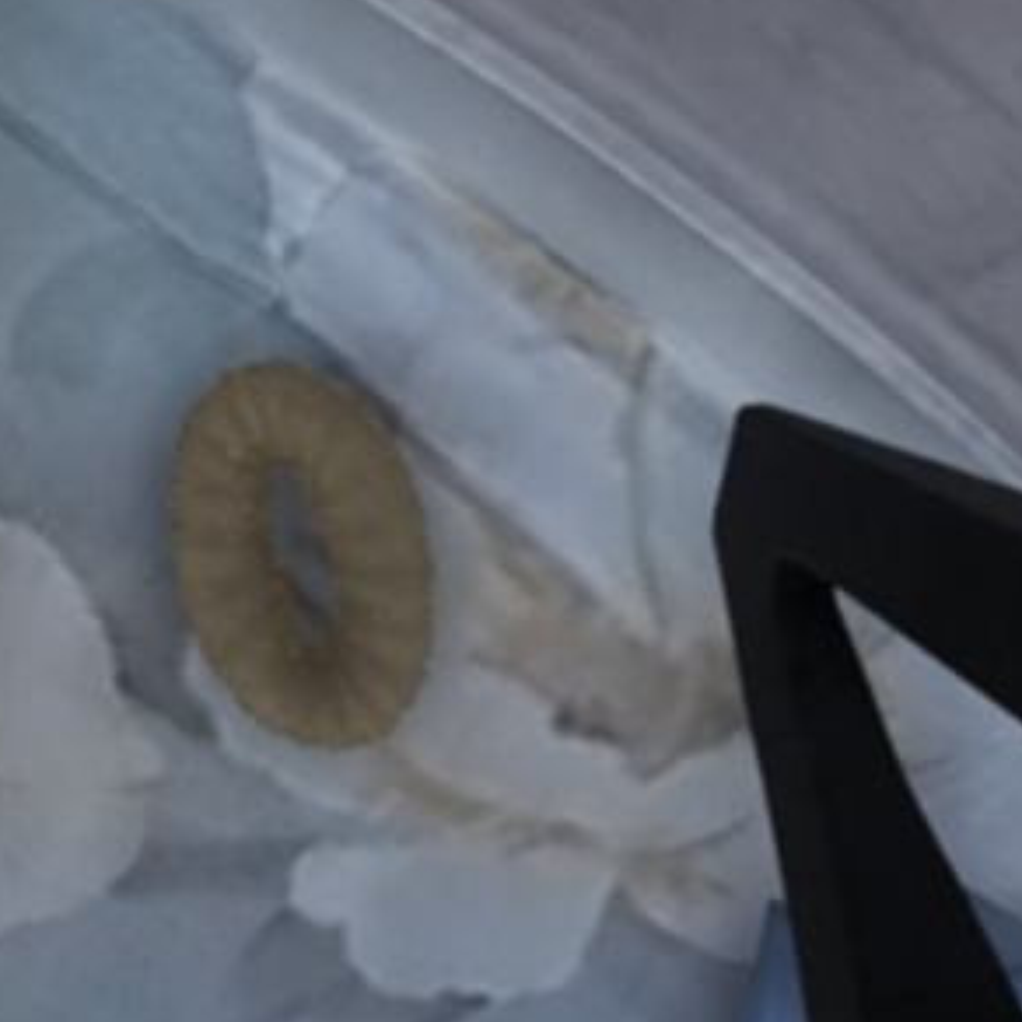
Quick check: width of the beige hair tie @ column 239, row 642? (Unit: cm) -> Approximately 2.9 cm.
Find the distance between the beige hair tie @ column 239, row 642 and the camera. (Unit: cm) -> About 10.9 cm.
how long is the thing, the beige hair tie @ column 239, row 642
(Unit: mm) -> It comes to about 47 mm.
